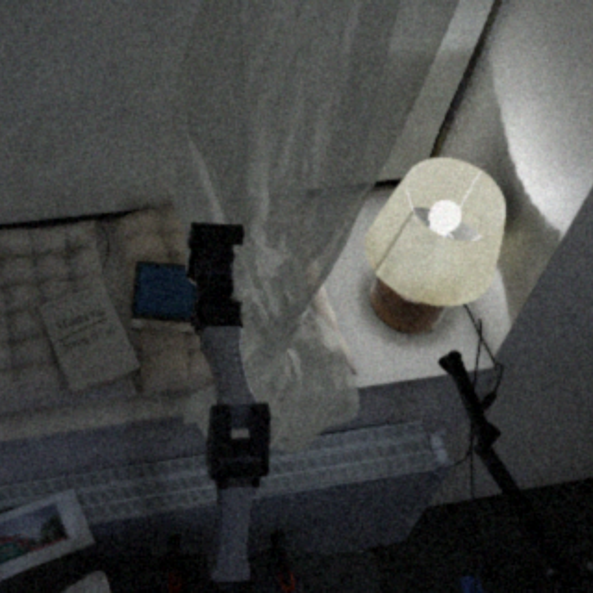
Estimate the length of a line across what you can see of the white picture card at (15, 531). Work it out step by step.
Physical size ≈ 12.2 cm
Edges: (6, 509), (30, 566)
Size in pixels = √((30 - 6)² + (566 - 509)²) = 62 px
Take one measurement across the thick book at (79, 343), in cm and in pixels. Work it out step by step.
Physical size ≈ 13.7 cm
Edges: (55, 353), (122, 327)
Size in pixels = √((122 - 55)² + (353 - 327)²) = 72 px
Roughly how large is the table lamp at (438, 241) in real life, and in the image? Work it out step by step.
Physical size ≈ 37.7 cm
Edges: (385, 322), (485, 172)
Size in pixels = √((485 - 385)² + (322 - 172)²) = 180 px
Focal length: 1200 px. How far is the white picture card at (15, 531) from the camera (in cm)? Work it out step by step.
Distance from the camera = focal length · physical size / size in pixels = 1200 · 12.2 / 62 = 236.1 cm
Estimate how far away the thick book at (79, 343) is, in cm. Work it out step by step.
Distance from the camera = focal length · physical size / size in pixels = 1200 · 13.7 / 72 = 228.3 cm
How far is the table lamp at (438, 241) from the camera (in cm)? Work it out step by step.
Distance from the camera = focal length · physical size / size in pixels = 1200 · 37.7 / 180 = 251.3 cm
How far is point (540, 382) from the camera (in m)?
2.620
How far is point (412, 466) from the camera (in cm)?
255.0
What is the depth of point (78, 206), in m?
2.478
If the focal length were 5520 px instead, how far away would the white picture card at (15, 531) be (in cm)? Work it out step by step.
Distance from the camera = focal length · physical size / size in pixels = 5520 · 12.2 / 62 = 1086.2 cm
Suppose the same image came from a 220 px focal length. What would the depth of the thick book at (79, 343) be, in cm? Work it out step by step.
Distance from the camera = focal length · physical size / size in pixels = 220 · 13.7 / 72 = 41.9 cm
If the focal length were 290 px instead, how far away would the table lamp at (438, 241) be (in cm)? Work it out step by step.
Distance from the camera = focal length · physical size / size in pixels = 290 · 37.7 / 180 = 60.7 cm
